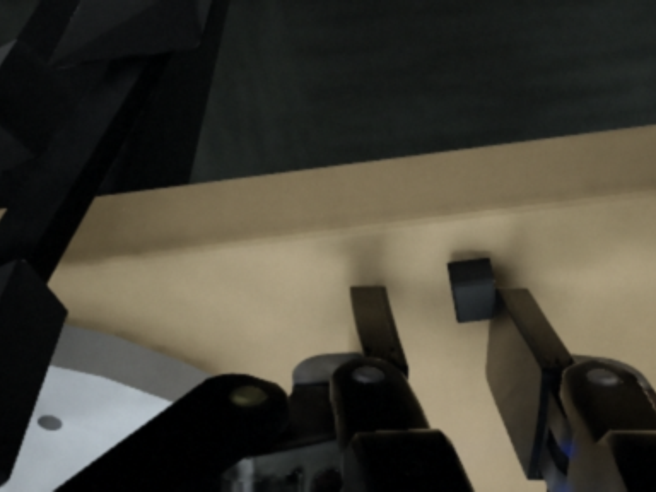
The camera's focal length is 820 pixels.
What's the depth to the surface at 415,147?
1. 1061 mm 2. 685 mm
1
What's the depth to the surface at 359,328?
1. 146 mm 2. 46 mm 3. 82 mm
1
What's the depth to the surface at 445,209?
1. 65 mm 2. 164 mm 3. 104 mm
2
